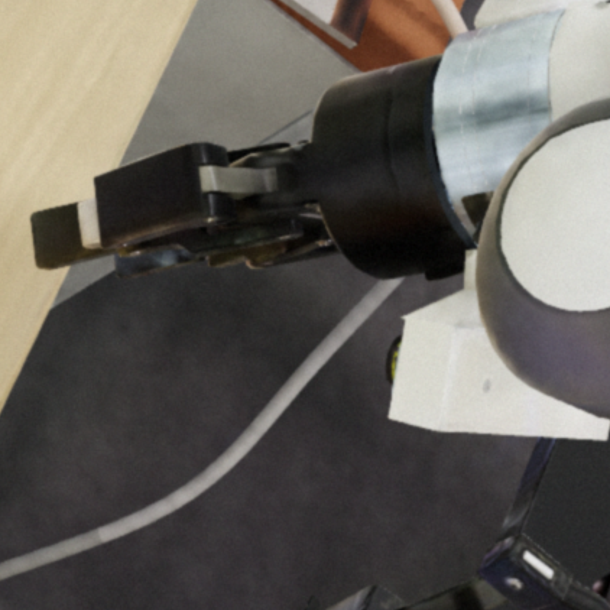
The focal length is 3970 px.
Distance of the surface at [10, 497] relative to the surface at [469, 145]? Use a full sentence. The segment joining the surface at [469, 145] and the surface at [10, 497] has a length of 1.09 m.
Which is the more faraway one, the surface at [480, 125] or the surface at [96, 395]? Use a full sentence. Comparing the surface at [96, 395] and the surface at [480, 125], the more distant object is the surface at [96, 395].
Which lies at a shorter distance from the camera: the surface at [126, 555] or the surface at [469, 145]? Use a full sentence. Of the surface at [126, 555] and the surface at [469, 145], the camera is closer to the surface at [469, 145].
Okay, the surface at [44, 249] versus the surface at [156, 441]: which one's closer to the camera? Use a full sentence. Measured from the camera, the closer of the surface at [44, 249] and the surface at [156, 441] is the surface at [44, 249].
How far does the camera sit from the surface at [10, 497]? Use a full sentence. The surface at [10, 497] sits 2.42 m from the camera.
